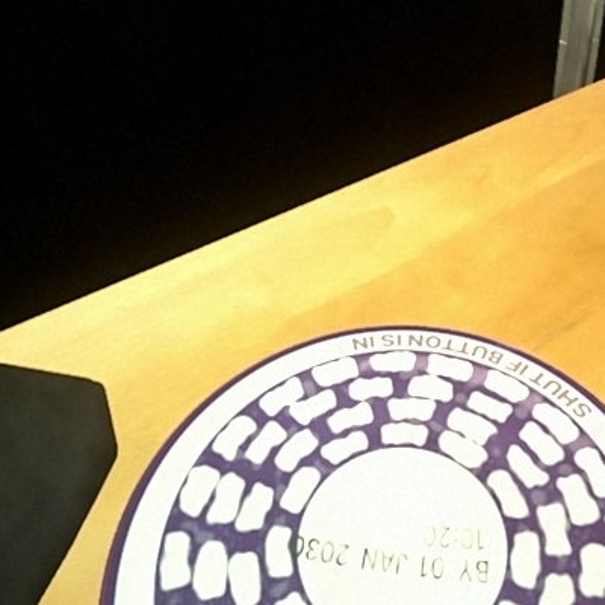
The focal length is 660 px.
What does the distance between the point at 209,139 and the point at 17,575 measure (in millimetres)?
584

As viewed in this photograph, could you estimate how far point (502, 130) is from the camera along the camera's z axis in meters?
0.407

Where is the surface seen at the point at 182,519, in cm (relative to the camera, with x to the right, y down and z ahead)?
(-1.3, 2.4, 8.3)

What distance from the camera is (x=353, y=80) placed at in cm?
65.3

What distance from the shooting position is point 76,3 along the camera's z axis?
51.2 cm

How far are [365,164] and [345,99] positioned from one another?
3.62 inches

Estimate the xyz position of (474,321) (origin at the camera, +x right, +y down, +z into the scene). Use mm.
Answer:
(76, 8, 288)

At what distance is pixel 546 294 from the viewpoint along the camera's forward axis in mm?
295

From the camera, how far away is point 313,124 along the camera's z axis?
2.156ft

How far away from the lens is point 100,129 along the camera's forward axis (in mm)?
584

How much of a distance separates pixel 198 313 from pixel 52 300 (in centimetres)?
30.2

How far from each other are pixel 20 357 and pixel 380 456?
24.8 cm

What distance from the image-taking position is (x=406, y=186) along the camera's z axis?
36.9 centimetres

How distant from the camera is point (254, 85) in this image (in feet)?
1.991

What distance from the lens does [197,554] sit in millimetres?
80

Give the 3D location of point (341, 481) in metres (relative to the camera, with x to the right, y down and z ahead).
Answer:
(0.005, 0.022, 0.086)
